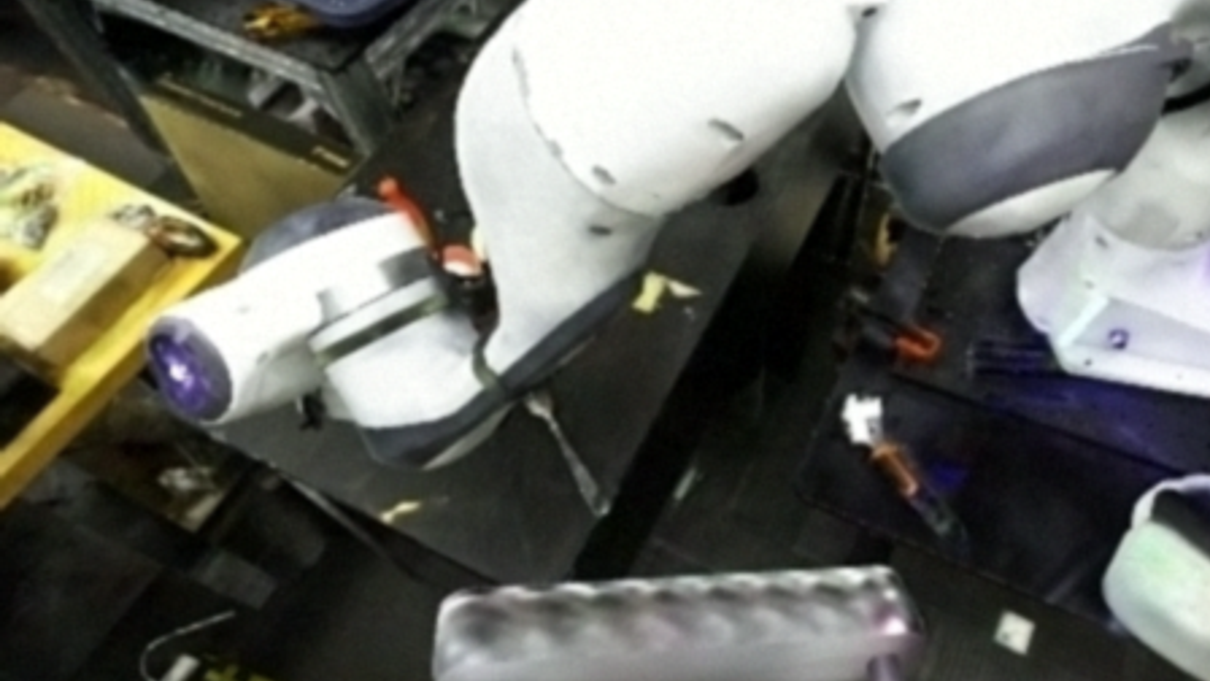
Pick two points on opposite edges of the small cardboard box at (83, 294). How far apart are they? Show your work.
Physical span ≈ 9.4 cm
Edges: (50, 259), (112, 324)
Span in pixels = √((112 − 50)² + (324 − 259)²) = 90 px
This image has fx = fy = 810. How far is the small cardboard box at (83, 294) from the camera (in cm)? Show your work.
Depth = focal length × physical span ÷ span in pixels = 810 × 9.4 ÷ 90 = 84.6 cm
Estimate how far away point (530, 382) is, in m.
0.45
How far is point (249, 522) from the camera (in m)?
1.58
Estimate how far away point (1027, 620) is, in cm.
142.3
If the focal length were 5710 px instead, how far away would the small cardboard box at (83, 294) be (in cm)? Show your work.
Depth = focal length × physical span ÷ span in pixels = 5710 × 9.4 ÷ 90 = 596.4 cm
